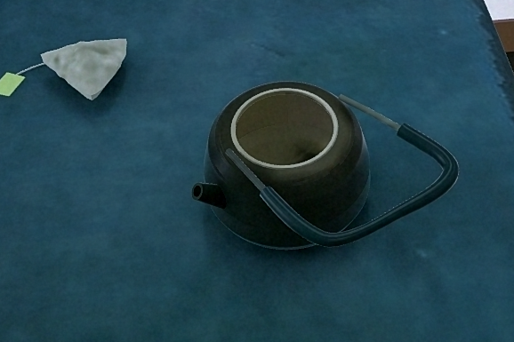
> Work out how far the tea bag at pixel (107, 55) is from the dark round pot at pixel (313, 187). Tell me briefly.
I get 187 mm.
> How wide is the dark round pot, for grasping purposes? Tell me briefly.
Somewhere near 115 mm.
> How far from the camera would you say the tea bag at pixel (107, 55) is? Tell me briefly.
Approximately 461 mm.
> So how far away from us is the dark round pot in this picture? Tell me briefly.
It's roughly 354 mm from the lens.
